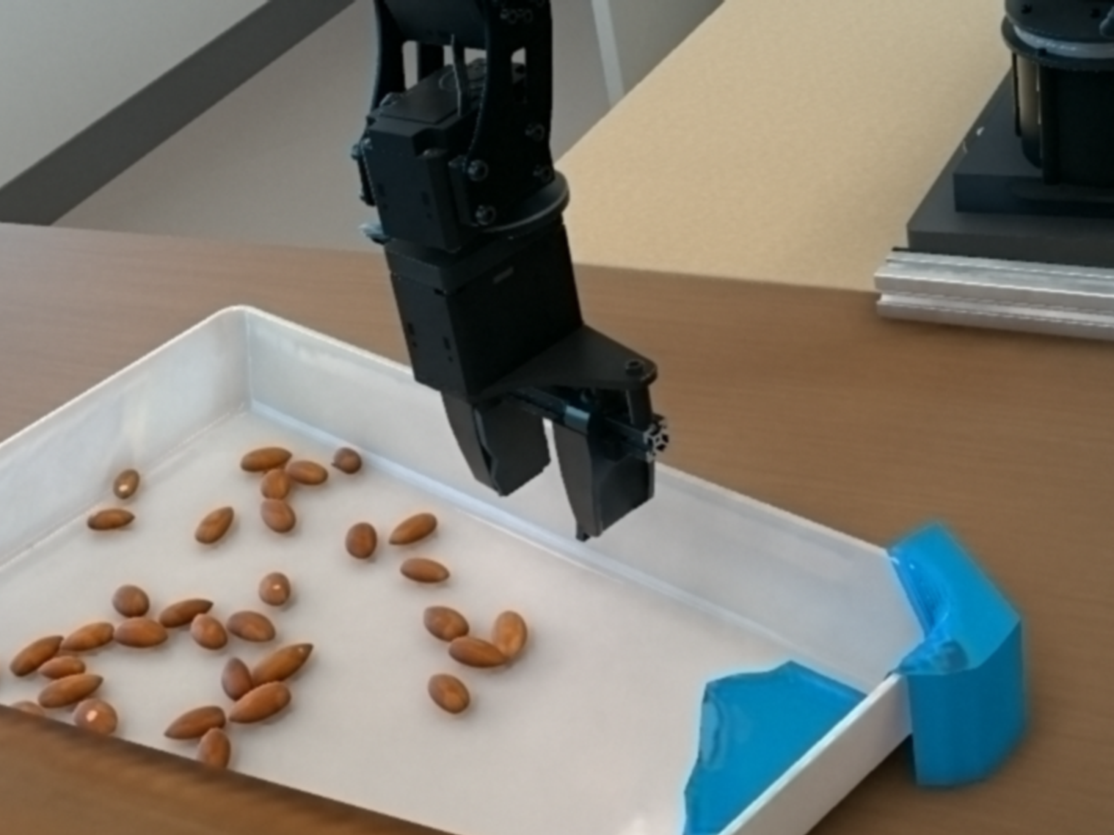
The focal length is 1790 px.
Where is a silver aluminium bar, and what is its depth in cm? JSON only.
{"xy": [929, 297], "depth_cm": 70.6}
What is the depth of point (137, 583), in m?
0.682
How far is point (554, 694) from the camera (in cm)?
57.6
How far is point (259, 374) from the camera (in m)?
0.760
